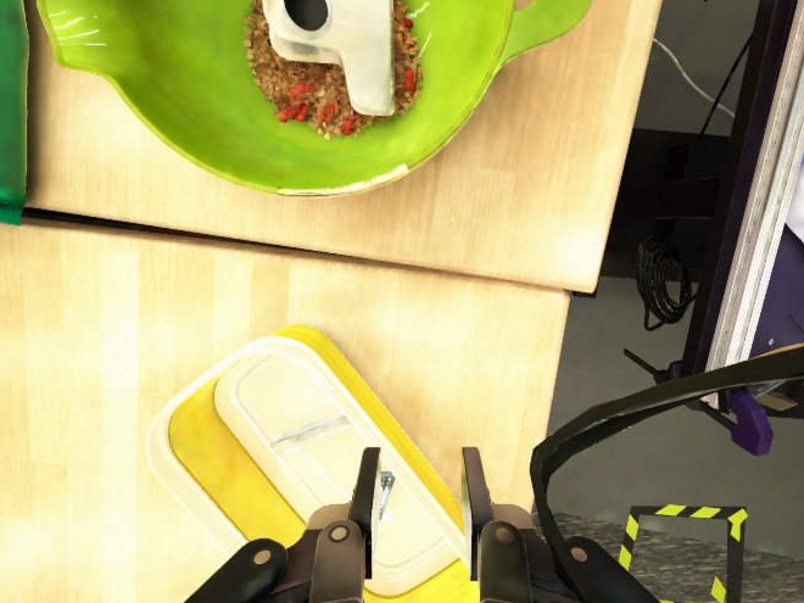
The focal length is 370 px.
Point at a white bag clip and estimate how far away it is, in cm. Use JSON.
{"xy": [345, 28], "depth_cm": 19.6}
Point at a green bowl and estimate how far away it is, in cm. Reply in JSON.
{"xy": [135, 3], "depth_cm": 18.1}
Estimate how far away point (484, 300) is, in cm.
27.0
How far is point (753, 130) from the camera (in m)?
0.44
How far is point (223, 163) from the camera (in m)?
0.18
